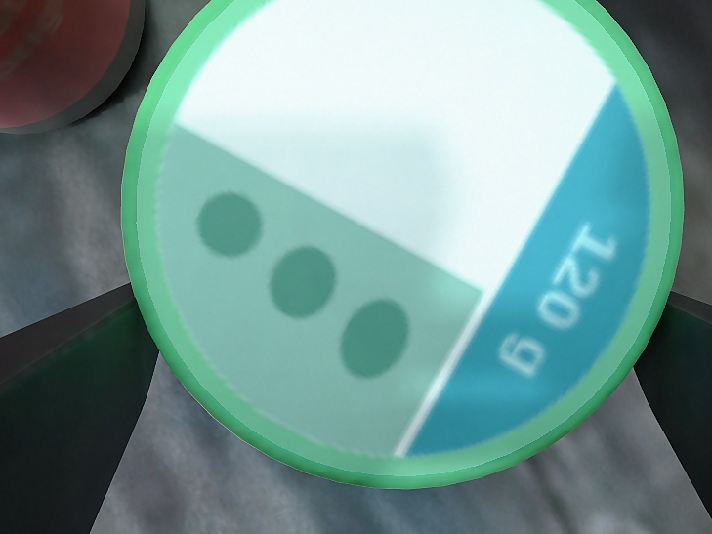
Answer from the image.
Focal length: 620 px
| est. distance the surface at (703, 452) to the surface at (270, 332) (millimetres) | 67 |
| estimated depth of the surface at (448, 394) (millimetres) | 98 |
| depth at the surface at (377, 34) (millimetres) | 93 |
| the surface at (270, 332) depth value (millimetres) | 96 |
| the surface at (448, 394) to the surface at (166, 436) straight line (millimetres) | 78 |
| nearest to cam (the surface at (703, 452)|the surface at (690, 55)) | surface at (703, 452) |
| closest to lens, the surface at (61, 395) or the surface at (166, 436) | surface at (61, 395) |
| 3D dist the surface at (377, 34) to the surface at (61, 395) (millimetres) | 67 |
